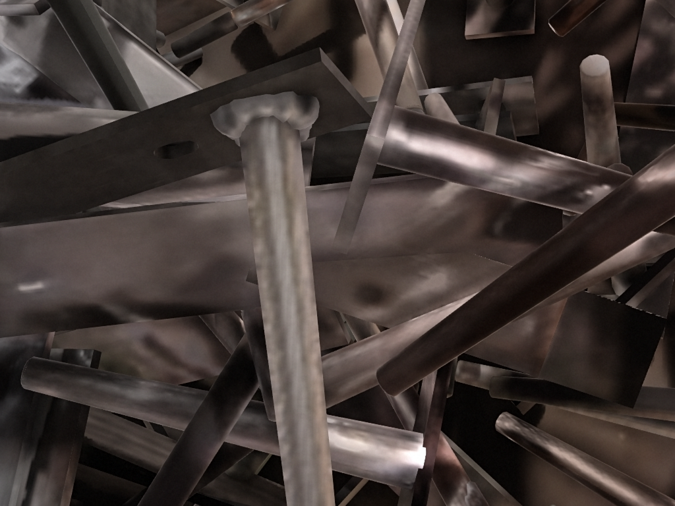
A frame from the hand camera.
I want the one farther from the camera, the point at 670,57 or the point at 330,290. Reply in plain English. The point at 670,57 is farther.
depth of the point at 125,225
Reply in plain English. It's about 28.3 cm away.
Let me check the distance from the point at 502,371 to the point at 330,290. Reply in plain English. Best guess: 12.5 cm.
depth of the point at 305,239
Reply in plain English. Around 22.7 cm.
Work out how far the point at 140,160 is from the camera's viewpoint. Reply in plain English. Roughly 25.9 cm from the viewpoint.
